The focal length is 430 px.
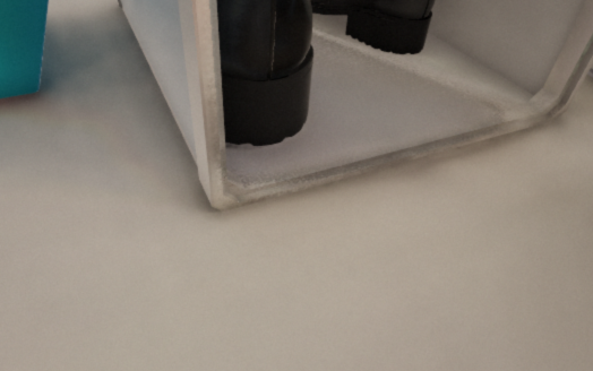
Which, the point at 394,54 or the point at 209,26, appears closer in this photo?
the point at 209,26

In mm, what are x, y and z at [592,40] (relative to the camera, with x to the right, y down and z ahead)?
(164, -81, 251)

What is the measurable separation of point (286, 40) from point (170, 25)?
0.054 m

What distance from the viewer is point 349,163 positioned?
0.226 m

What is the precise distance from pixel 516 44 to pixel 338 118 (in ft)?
0.446

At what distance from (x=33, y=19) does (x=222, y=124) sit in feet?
0.461

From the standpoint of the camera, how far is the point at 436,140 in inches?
9.72

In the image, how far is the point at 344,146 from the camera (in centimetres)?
23.8

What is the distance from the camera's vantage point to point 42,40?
0.242m

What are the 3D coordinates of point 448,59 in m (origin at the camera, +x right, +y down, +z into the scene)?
(0.112, -0.093, 0.328)

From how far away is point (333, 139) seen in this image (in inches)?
9.53

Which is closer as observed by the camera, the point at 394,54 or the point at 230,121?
the point at 230,121

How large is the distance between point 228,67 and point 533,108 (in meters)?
0.196

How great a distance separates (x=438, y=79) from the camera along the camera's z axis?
0.302m

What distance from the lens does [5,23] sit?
22.4cm

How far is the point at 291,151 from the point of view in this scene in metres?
0.232

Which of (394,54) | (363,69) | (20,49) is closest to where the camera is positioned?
(20,49)

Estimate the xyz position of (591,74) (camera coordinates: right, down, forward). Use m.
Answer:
(0.215, -0.082, 0.329)

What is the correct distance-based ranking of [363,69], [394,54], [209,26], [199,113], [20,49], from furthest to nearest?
[394,54]
[363,69]
[20,49]
[199,113]
[209,26]

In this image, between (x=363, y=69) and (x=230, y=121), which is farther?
(x=363, y=69)

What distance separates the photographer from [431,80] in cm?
30.1

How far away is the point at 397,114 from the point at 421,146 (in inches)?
1.22

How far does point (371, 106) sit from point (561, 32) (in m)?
0.118
